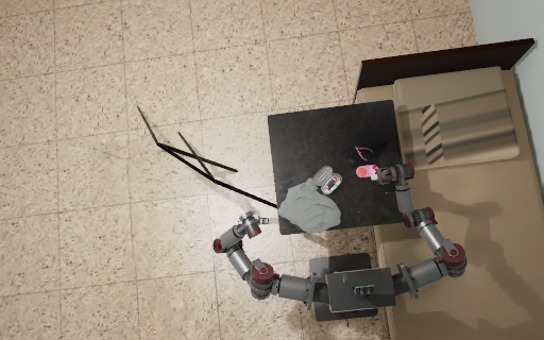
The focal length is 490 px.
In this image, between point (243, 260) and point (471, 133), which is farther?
point (471, 133)

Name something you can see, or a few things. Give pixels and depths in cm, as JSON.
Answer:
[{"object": "clear plastic box", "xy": [327, 172], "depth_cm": 272.3}, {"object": "striped pillow", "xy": [427, 103], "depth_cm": 294.0}, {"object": "grey fabric garment", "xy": [300, 199], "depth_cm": 272.7}]

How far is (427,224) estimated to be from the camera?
7.801ft

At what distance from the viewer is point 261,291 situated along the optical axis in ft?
7.138

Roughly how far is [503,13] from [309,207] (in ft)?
6.042

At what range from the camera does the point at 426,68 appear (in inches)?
116.69

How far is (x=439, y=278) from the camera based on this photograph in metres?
2.140

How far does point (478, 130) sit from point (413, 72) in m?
0.512

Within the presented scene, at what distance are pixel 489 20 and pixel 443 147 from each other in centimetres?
117.0

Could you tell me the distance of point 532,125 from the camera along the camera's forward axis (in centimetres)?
298.0

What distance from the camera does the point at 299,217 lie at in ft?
8.868

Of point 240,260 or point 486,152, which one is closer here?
point 240,260

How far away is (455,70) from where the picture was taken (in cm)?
304.4

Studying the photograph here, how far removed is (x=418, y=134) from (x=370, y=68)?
18.83 inches

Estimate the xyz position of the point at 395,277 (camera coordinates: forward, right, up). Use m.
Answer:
(2.164, 0.543, -0.473)

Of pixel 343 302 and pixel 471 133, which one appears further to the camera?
pixel 471 133

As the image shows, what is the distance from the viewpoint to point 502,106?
290.0 cm

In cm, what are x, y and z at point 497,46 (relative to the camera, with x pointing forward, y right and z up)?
(278.8, 127.5, 69.9)
